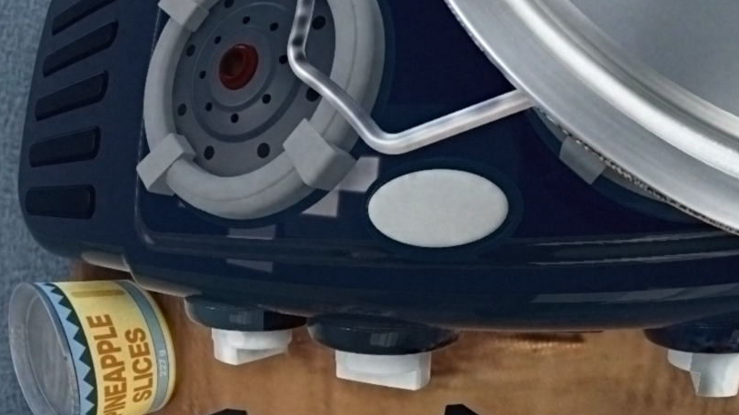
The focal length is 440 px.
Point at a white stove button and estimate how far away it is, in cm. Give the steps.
Position in the image: (427, 209)
Opposite edges: (368, 207), (507, 207)
Apparent size = 507 - 368 = 139 px
Real size ≈ 2.9 cm
Depth = focal length × real size / apparent size = 440 × 2.9 / 139 = 9.2 cm
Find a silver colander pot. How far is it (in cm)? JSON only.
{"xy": [430, 128], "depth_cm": 4.8}
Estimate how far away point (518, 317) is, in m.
0.09
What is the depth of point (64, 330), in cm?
12.6
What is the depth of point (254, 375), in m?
0.15
